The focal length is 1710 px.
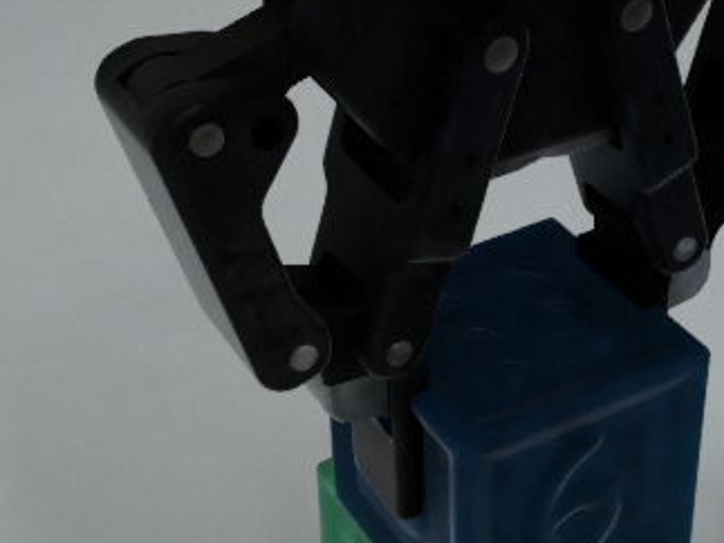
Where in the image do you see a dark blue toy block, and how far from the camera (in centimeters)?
[608,427], 31.2 centimeters

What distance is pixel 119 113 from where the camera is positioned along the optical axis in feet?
0.86

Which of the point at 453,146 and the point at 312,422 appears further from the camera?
the point at 312,422

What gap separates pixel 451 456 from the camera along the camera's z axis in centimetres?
29.8

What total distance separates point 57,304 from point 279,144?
0.49 meters

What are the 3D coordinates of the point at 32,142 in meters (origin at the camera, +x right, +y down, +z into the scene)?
(-0.164, -0.064, 0.851)

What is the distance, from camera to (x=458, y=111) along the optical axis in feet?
0.88

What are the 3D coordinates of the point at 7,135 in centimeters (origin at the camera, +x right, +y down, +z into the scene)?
(-17.7, -6.8, 85.7)

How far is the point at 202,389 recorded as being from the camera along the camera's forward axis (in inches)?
26.92

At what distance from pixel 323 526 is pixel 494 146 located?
0.16m

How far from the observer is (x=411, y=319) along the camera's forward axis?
29.2 cm

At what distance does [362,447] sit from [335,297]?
0.05m

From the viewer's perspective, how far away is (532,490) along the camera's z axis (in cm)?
31.1

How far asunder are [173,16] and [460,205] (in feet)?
2.31

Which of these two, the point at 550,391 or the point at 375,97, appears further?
the point at 550,391

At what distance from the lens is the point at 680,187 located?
12.09 inches

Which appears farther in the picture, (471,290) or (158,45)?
(471,290)

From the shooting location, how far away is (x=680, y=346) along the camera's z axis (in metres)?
0.31
